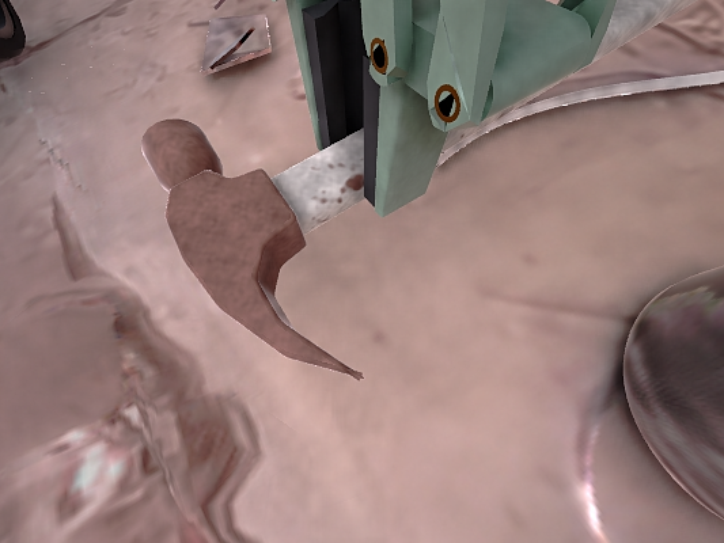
Query: What's the camera depth reading for the flat metal plate at column 239, row 42?
[A] 3.7 inches
[B] 8.1 inches
[C] 1.7 inches
Result: B
Query: In this picture, how far from the camera is the spot at column 635, row 21?
[A] 12.1 inches
[B] 5.5 inches
Result: B
Query: At what distance from the camera does the spot at column 711, row 299 appear?
[A] 2.5 inches
[B] 5.0 inches
Result: B
Query: depth of the spot at column 357, row 111
[A] 2.5 inches
[B] 4.5 inches
Result: B
Query: So how far away from us is the spot at column 296, row 246 in this picture?
[A] 2.1 inches
[B] 1.0 inches
[C] 9.2 inches
[D] 4.3 inches
Result: D
Query: Tell me how far into the scene the spot at column 337, row 193 sits, measured from the camera.
[A] 4.1 inches
[B] 8.7 inches
Result: A
Query: is the camera less than 2.7 inches away from the spot at column 220, row 211
[A] Yes
[B] No
Result: B
Query: What depth would a depth sensor at the camera report for the spot at column 382, row 204?
[A] 4.0 inches
[B] 2.7 inches
Result: A
